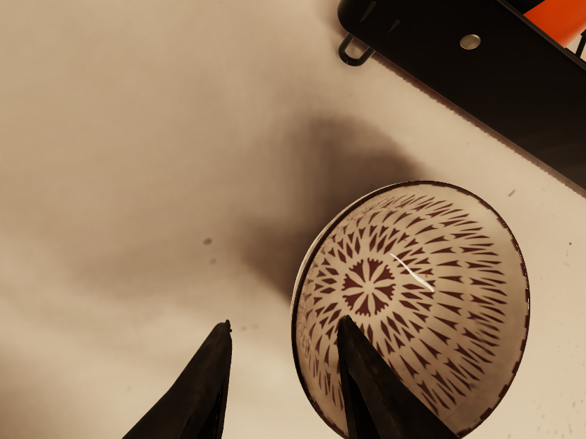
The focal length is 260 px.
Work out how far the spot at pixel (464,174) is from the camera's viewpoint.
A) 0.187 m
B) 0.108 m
A
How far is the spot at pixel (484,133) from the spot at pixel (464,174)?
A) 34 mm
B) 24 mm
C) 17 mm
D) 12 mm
A
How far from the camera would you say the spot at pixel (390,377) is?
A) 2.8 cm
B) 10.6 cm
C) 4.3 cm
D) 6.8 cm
D
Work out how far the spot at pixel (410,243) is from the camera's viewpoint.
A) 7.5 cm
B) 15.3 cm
B
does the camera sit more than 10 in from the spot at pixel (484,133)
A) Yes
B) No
B
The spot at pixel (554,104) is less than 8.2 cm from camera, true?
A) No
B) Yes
A
